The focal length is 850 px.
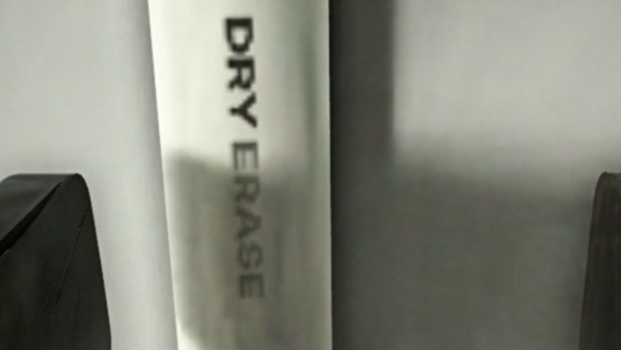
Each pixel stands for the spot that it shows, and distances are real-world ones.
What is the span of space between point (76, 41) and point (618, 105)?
0.211 feet

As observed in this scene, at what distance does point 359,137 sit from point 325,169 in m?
0.01

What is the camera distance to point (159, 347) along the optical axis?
0.377 ft

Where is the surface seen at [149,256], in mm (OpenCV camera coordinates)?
(-21, 10, 110)

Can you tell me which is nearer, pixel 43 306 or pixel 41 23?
pixel 43 306

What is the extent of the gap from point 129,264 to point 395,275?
3.4 centimetres

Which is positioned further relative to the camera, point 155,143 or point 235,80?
point 155,143

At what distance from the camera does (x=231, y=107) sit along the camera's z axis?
0.08m

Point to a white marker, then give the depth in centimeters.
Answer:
(243, 294), 9.2 centimeters

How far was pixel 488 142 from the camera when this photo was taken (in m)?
0.10

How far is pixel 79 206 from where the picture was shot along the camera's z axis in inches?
3.06

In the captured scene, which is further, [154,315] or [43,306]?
[154,315]

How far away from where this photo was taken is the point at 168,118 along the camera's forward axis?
89 millimetres

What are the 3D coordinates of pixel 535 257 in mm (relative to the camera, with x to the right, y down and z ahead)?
(29, 11, 108)

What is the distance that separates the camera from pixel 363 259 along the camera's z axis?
4.29 inches

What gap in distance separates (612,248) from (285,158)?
0.03 m

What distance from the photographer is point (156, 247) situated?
0.11 metres

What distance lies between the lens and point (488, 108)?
0.10 metres
